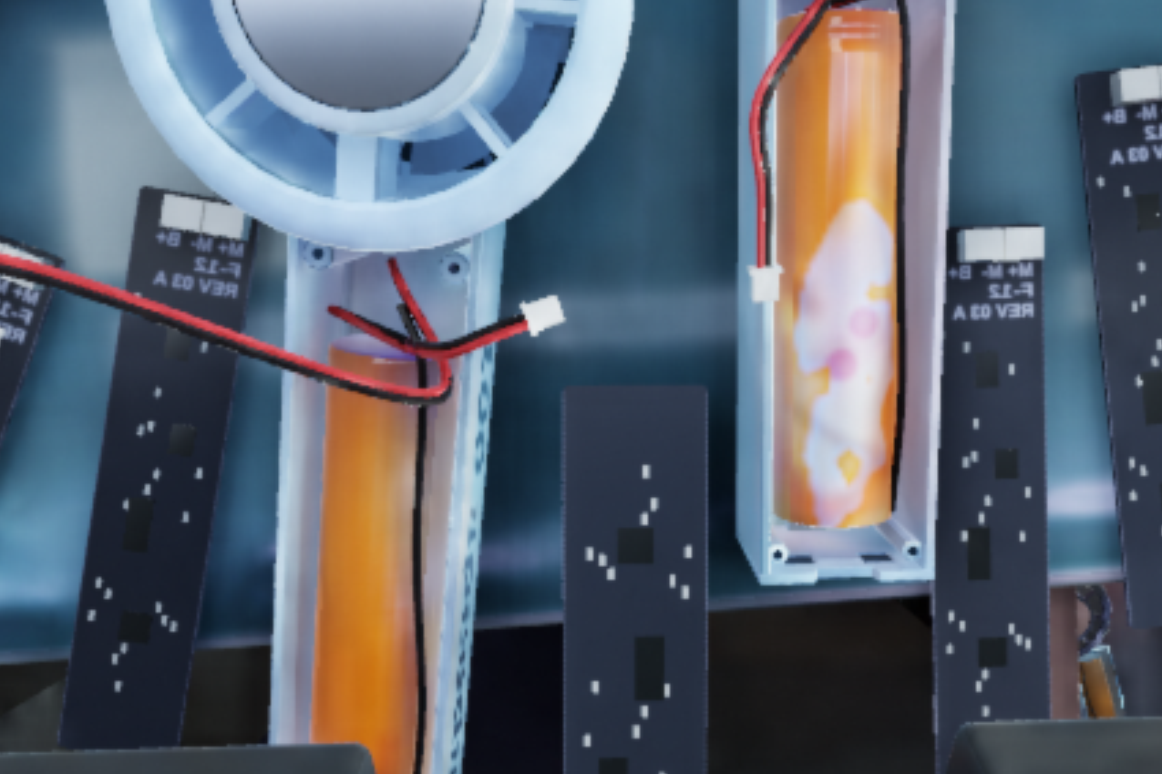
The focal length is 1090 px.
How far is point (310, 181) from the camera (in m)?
0.13
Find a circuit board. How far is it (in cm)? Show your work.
Location: (635, 477)
Edges: (563, 667), (707, 667)
Size in the image = 707 − 563 = 144 px
Actual size ≈ 2.0 cm
Distance from the camera = focal length × actual size / size in the image = 1090 × 2.0 / 144 = 15.1 cm
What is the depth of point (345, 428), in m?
0.15
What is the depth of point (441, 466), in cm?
15.8
